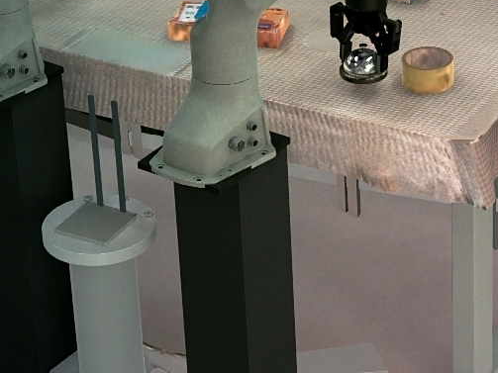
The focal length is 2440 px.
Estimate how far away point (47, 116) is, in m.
4.42
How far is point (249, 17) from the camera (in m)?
3.95
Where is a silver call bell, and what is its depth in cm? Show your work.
Position in the image: (354, 63)
Edges: (348, 54), (376, 82)
Size in pixels = sqrt((376 - 348)**2 + (82 - 54)**2) = 40 px
Real size ~ 7.0 cm
Distance = focal length * real size / size in pixels = 2440 * 7.0 / 40 = 427.0 cm
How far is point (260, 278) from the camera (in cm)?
421.1
